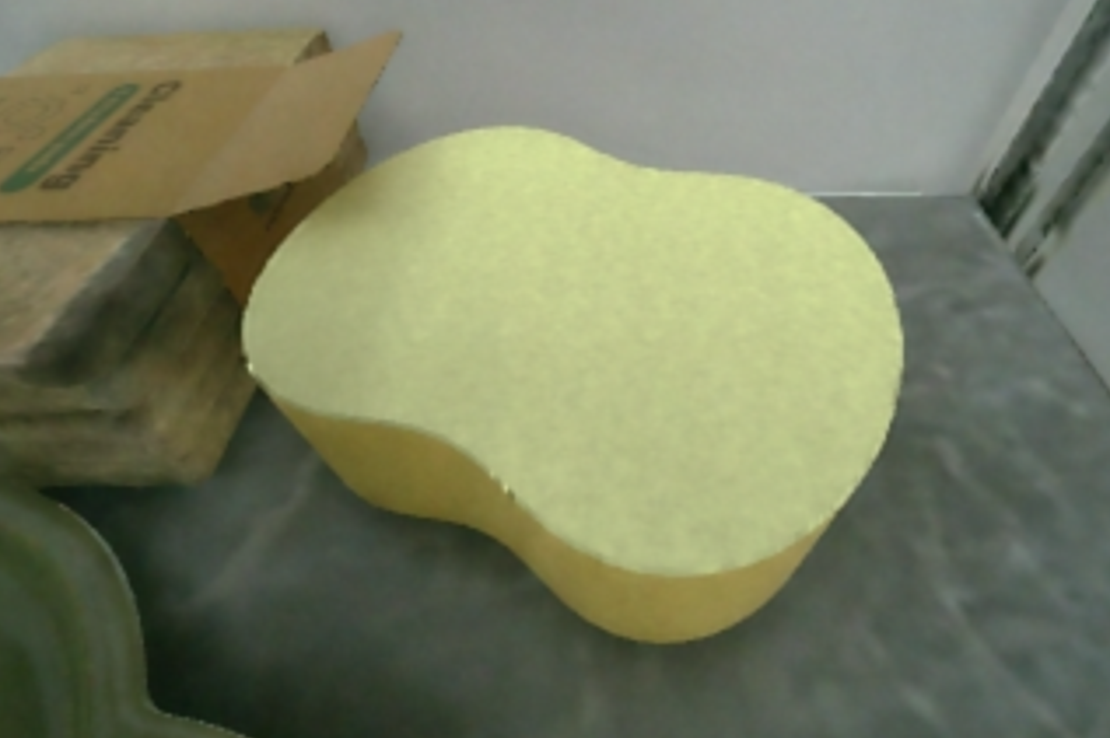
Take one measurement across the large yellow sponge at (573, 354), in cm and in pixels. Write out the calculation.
Real size ≈ 9.5 cm
Opposite edges: (479, 529), (673, 171)
Size in the image = sqrt((673 - 479)^2 + (529 - 171)^2) = 407 px
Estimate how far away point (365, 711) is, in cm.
10.9
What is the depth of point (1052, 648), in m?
0.11
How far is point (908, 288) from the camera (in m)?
0.17
